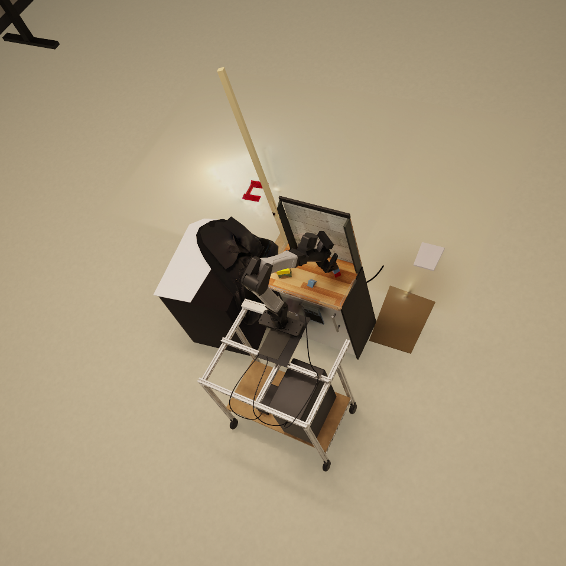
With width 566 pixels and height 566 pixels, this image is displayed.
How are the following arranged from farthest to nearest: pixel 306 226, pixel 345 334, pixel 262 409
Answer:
pixel 345 334, pixel 306 226, pixel 262 409

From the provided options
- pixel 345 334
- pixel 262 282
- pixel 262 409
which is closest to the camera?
pixel 262 282

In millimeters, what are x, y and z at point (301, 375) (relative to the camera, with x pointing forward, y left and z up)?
(2770, -78, -398)

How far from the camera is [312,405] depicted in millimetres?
2746

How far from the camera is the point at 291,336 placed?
2792 mm

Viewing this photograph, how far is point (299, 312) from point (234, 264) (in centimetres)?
39.0

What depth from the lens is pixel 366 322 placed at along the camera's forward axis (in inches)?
126.13

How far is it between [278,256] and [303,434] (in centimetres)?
81.8

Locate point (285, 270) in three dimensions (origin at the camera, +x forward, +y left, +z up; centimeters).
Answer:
(293.0, -0.9, 5.8)

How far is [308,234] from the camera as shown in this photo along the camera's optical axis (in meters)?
2.693

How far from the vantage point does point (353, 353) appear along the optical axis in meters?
3.216

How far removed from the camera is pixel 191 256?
324.5 centimetres

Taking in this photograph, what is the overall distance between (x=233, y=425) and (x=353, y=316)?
0.814 metres

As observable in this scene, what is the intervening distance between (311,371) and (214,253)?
835mm

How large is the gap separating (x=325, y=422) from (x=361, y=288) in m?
0.638

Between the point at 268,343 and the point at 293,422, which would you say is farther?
the point at 268,343

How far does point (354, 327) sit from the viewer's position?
306.3cm

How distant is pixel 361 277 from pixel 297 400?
64.3 cm

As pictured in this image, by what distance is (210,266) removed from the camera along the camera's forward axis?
10.412 feet

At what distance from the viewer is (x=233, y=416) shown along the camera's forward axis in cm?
315.8

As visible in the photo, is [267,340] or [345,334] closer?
[267,340]

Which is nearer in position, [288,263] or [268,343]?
[288,263]

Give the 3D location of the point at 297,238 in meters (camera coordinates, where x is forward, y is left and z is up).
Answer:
(2.984, -0.067, 0.207)
